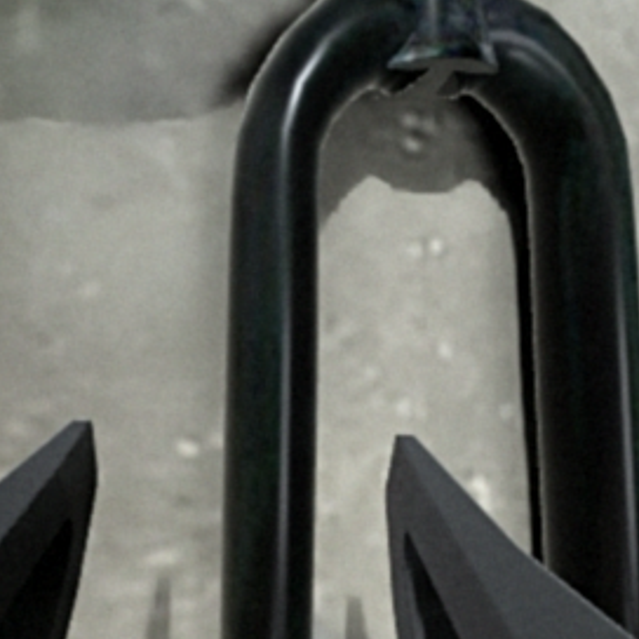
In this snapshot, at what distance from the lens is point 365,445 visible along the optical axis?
0.206 m

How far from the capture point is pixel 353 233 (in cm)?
20.4

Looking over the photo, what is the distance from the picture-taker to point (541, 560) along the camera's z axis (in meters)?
0.222

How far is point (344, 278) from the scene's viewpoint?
0.668ft

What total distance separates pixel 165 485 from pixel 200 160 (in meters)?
0.091

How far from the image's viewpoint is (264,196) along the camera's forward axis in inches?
6.14

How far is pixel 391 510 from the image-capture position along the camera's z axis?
0.112 metres

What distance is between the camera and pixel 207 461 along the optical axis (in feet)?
0.633

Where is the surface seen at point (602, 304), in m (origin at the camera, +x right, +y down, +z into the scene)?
(0.071, -0.005, 0.182)

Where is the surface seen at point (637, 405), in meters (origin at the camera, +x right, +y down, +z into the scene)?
(0.080, 0.021, 0.183)

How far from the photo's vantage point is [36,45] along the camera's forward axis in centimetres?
17.8

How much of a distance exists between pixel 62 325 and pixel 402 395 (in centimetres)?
10.0

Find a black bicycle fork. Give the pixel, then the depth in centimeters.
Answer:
(398,41), 16.7 centimeters
